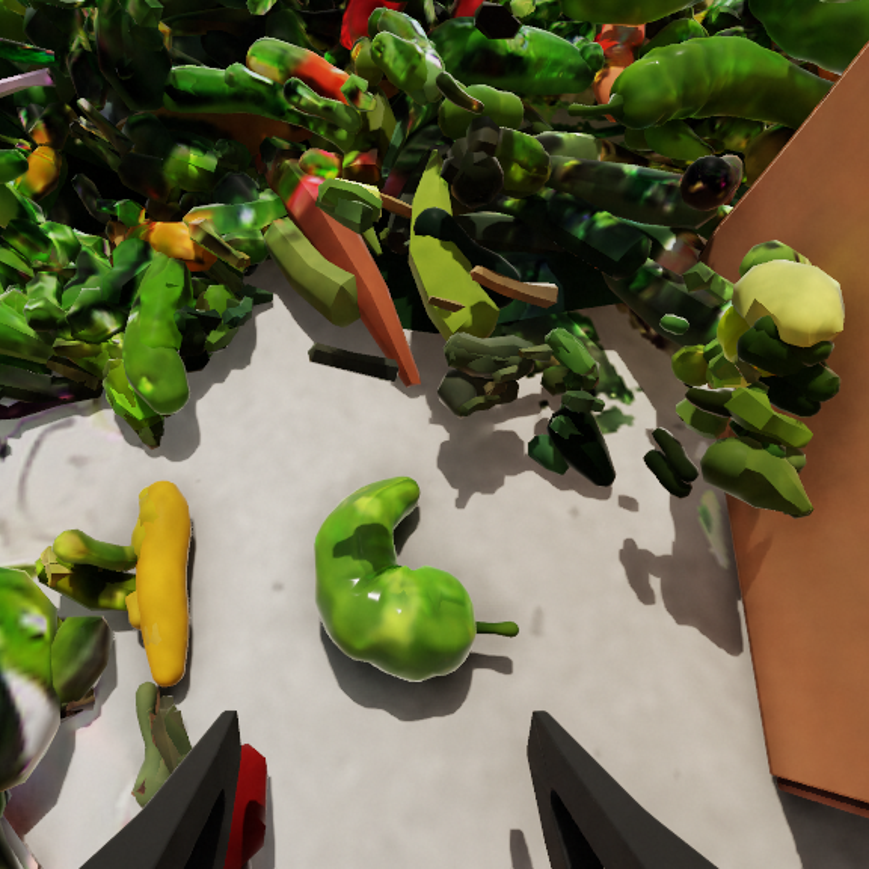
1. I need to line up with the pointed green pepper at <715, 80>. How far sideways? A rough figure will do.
Right 13 cm
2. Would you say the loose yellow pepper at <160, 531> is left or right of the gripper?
Left
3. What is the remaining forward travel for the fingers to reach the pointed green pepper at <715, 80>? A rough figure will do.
15 cm
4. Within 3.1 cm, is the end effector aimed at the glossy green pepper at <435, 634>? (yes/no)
Yes
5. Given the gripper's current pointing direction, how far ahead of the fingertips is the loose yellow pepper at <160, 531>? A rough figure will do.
6 cm
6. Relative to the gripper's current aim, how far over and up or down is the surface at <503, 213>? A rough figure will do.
Right 5 cm and up 11 cm
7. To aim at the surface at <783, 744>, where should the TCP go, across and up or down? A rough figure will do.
Right 11 cm and down 3 cm
